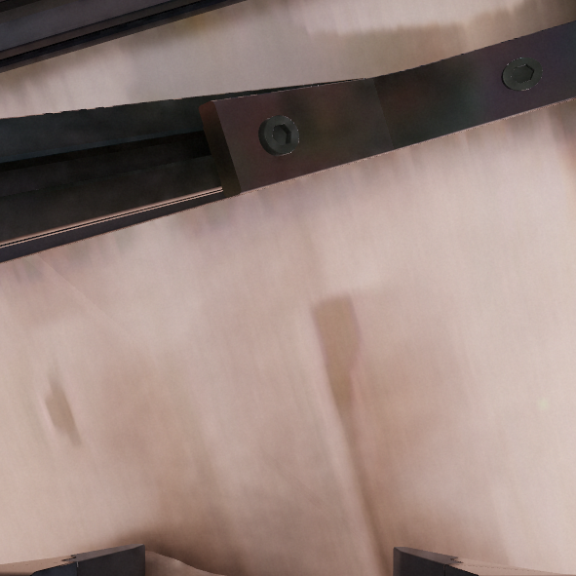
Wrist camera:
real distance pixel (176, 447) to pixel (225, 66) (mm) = 127
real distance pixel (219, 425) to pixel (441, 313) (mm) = 84
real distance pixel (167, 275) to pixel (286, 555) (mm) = 107
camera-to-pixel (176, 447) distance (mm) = 213
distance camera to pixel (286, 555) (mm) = 220
